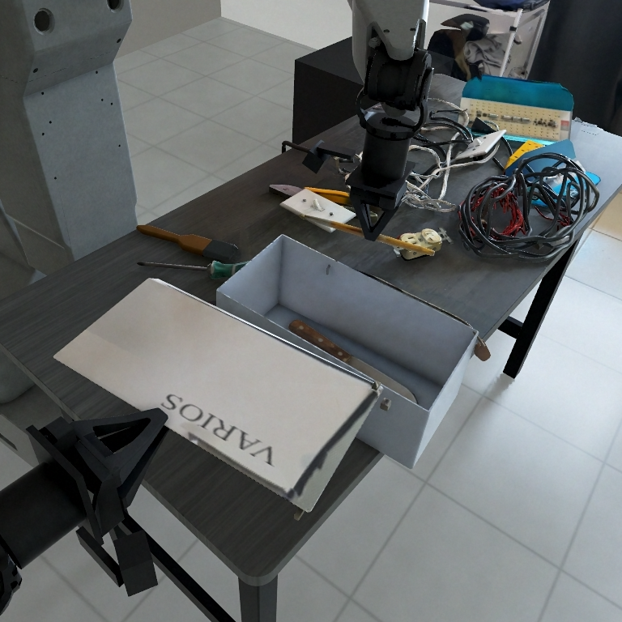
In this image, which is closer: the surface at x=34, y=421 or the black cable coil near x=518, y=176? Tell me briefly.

The nearer one is the black cable coil near x=518, y=176.

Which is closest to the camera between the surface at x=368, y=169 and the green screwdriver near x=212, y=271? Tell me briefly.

The surface at x=368, y=169 is closest.

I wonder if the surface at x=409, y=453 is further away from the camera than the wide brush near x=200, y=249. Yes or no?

no

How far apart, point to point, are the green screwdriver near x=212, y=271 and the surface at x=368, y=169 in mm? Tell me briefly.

About 289 millimeters apart.

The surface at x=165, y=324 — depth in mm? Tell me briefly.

609 millimeters, roughly.

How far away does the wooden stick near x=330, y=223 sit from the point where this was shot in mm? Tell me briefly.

843 millimeters or so.

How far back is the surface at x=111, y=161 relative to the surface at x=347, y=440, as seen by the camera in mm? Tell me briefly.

I'd say 521 millimeters.

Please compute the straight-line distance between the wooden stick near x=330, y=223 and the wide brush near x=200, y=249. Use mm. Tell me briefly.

roughly 228 millimeters

